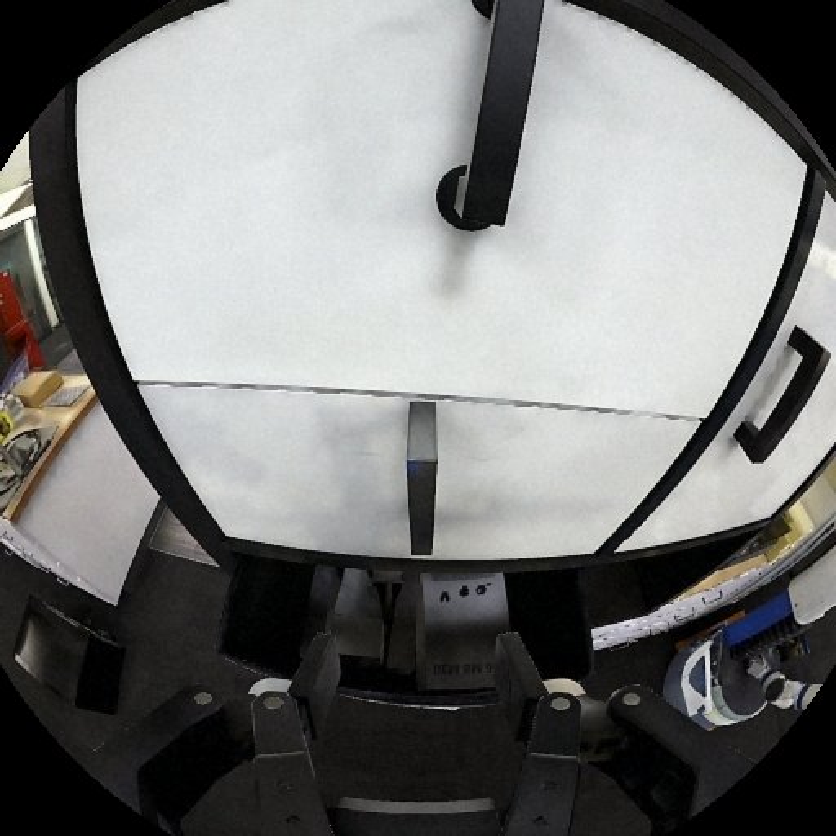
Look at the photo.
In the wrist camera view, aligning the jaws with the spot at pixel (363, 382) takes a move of 22mm left and 105mm up.
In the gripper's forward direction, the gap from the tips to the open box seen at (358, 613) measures 283mm.
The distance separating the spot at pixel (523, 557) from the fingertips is 177mm.
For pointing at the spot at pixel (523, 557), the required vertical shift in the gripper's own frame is down.
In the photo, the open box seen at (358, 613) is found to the left of the gripper.
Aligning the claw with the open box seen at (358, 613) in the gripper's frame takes 77mm left and 146mm down.
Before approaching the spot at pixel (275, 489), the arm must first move 89mm left and 50mm up.
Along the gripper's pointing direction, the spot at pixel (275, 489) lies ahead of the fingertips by 84mm.
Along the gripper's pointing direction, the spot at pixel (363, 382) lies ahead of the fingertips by 25mm.
